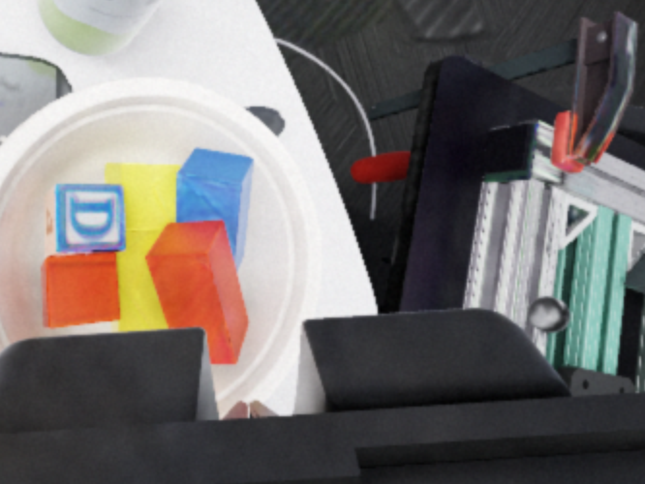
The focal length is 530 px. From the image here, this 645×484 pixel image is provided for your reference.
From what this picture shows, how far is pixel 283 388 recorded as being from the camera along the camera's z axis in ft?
1.03

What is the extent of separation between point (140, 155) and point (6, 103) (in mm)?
66

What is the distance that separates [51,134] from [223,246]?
0.09 meters

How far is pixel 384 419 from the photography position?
4.0 centimetres

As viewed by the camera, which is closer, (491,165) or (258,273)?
(258,273)

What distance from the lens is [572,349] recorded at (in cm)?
40.9

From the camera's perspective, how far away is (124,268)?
0.23 meters

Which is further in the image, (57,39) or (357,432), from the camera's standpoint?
(57,39)

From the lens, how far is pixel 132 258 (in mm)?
228

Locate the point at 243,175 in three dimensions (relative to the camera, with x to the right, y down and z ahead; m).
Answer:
(-0.036, -0.030, 0.227)

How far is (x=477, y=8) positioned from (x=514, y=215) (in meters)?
1.34

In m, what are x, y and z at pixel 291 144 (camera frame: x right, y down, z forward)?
(-0.020, -0.059, 0.313)

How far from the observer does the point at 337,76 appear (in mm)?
1236

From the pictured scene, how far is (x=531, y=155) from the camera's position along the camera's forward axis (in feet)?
1.22

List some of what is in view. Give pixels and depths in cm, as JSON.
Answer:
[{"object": "letter block", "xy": [68, 231], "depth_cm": 20.0}, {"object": "blue block", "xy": [214, 192], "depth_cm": 22.4}, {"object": "small red block", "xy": [74, 291], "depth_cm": 20.8}]

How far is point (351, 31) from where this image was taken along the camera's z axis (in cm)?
126.8

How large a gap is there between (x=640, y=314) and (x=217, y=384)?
1.331 feet
